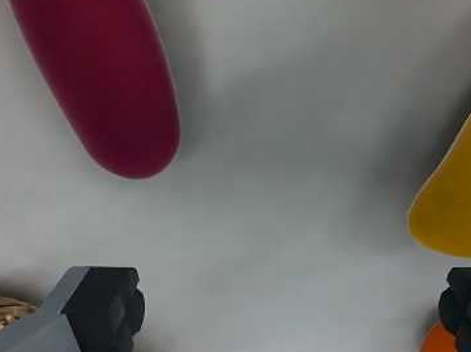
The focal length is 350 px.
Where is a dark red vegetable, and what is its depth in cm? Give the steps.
Position in the image: (135, 134)
Opposite edges: (45, 82), (159, 34)
Size in pixels = sqrt((159 - 45)**2 + (82 - 34)**2) = 124 px
Actual size ~ 4.1 cm
Distance from the camera = focal length * actual size / size in pixels = 350 * 4.1 / 124 = 11.6 cm
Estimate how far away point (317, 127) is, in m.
0.157
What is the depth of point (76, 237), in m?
0.190
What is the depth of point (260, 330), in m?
0.221
